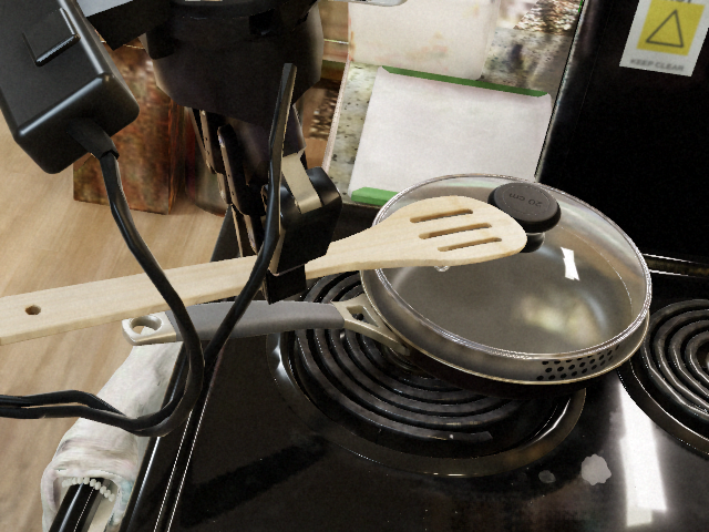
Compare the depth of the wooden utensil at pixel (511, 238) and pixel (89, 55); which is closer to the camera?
pixel (89, 55)

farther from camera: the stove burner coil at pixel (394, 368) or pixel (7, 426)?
pixel (7, 426)

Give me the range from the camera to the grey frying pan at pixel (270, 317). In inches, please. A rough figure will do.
26

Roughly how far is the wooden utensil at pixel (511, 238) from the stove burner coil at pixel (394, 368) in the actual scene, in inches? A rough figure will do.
7

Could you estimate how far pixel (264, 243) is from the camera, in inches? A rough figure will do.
14

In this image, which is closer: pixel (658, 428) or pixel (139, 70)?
pixel (658, 428)

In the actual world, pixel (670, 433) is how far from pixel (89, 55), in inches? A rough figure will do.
21

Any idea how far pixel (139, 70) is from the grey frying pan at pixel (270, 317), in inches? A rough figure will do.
65

